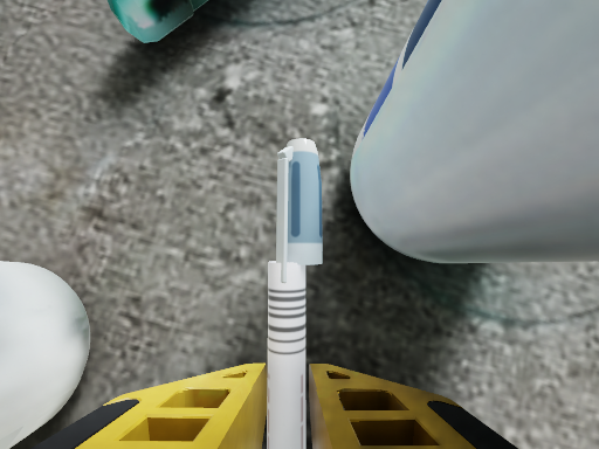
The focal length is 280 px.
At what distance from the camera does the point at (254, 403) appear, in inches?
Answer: 2.5 in
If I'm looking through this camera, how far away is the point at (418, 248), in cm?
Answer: 9.6 cm
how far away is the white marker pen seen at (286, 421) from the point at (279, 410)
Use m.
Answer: 0.003 m
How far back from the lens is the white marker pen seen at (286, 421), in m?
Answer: 0.074 m
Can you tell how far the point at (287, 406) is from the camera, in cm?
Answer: 7.4 cm
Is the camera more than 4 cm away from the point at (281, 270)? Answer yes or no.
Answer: Yes
